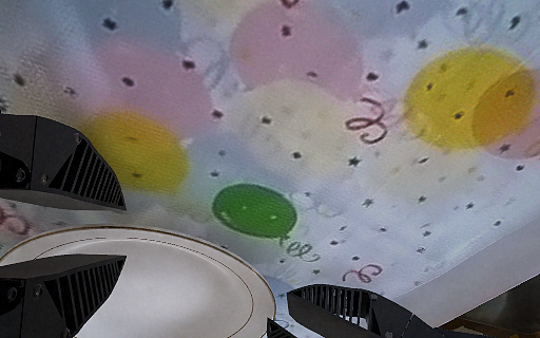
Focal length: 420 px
Q1. Who is nearer to the camera, point (139, 232) or point (15, 148)? Use a full sentence.
A1. Of point (139, 232) and point (15, 148), the one in front from the camera's view is point (15, 148).

Q2. Who is nearer to the camera, point (206, 288) or point (51, 269)? Use a full sentence.
A2. Of point (206, 288) and point (51, 269), the one in front from the camera's view is point (51, 269).

Q3. Who is nearer to the camera, point (500, 322) or point (92, 186)? Use a full sentence.
A3. Of point (500, 322) and point (92, 186), the one in front from the camera's view is point (92, 186).

Q4. distance from point (500, 322) to point (15, 148)? Tell me briefly.
A4. The Euclidean distance from point (500, 322) to point (15, 148) measures 109.5 cm.

Q5. How far is point (83, 186) from where the picture was taken? Tell me briefly.
A5. The scene depth at point (83, 186) is 15.0 cm.

